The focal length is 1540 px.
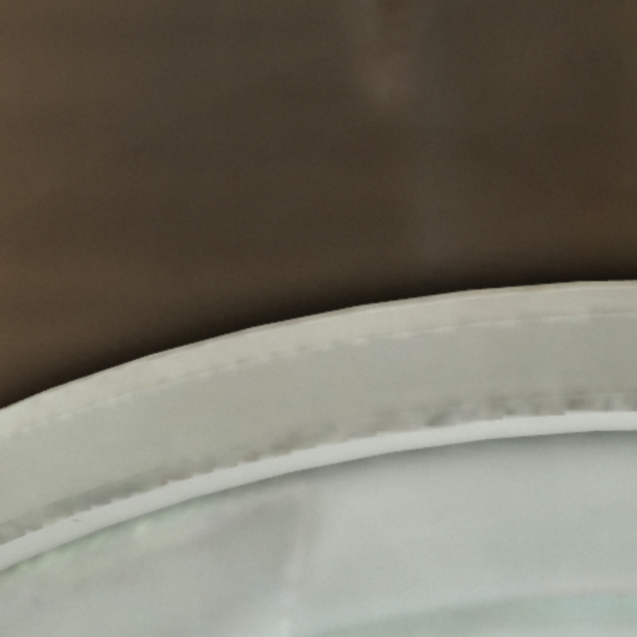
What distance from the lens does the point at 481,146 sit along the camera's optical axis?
14.8 centimetres

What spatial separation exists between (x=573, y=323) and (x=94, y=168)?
0.050 m

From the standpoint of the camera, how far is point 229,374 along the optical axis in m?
0.136

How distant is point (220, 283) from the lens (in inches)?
5.95

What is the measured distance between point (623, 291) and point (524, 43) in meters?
0.029

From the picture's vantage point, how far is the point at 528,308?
0.436 feet

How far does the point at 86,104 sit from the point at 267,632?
5.3cm

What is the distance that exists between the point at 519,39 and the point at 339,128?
0.064 feet

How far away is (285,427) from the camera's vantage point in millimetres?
135

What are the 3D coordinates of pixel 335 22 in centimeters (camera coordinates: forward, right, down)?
(14.8, 0.2, -2.9)

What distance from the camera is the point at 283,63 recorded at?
5.85 inches

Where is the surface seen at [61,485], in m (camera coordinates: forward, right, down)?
(0.138, -0.022, 0.015)

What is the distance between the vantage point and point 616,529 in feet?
0.470

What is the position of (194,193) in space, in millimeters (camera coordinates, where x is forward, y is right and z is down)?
(150, -12, -12)

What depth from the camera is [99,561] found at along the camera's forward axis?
149mm

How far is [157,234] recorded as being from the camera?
151 mm
